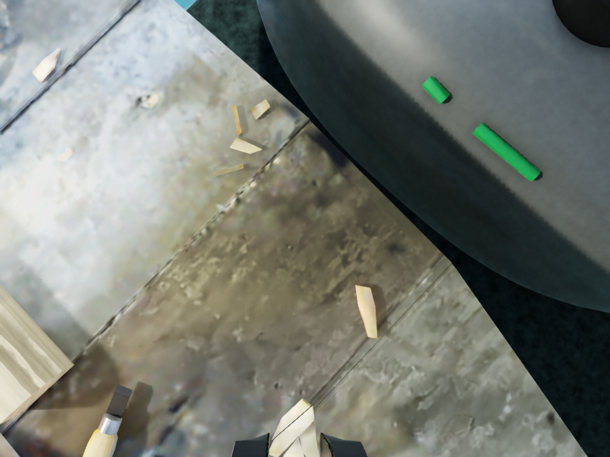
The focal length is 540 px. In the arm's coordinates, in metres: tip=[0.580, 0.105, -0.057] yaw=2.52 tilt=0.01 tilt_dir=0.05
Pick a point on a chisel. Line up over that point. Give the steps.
Chisel: at (113, 418)
Spot straight below the gripper: (293, 416)
Error right in the image ≈ -0.081 m
Error up in the image ≈ 0.001 m
Image right, in the arm's axes = (cos(yaw), sin(yaw)) = (cos(2.52), sin(2.52)) = (-0.813, 0.582)
Image up, in the arm's axes = (-sin(yaw), cos(yaw)) = (-0.582, -0.813)
Move = error right * image right + error up * image up = -0.081 * (-0.813, 0.582) + 0.001 * (-0.582, -0.813) = (0.065, -0.048) m
Target = tip + move = (0.580, 0.105) + (0.065, -0.048) = (0.645, 0.057) m
Length of the move = sqrt(0.065^2 + (-0.048)^2) = 0.081 m
Already lined up (within 0.02 m)? 0.081 >= 0.02, so no
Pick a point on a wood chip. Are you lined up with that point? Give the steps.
Wood chip: at (48, 60)
Spot straight below the gripper: (293, 416)
Error right in the image ≈ -0.120 m
Error up in the image ≈ 0.166 m
Image right, in the arm's axes = (cos(yaw), sin(yaw)) = (cos(2.52), sin(2.52)) = (-0.813, 0.582)
Image up, in the arm's axes = (-sin(yaw), cos(yaw)) = (-0.582, -0.813)
Move = error right * image right + error up * image up = -0.120 * (-0.813, 0.582) + 0.166 * (-0.582, -0.813) = (0.001, -0.205) m
Target = tip + move = (0.580, 0.105) + (0.001, -0.205) = (0.581, -0.100) m
Length of the move = sqrt(0.001^2 + (-0.205)^2) = 0.205 m
Lined up (within 0.02 m)? 0.205 >= 0.02, so no
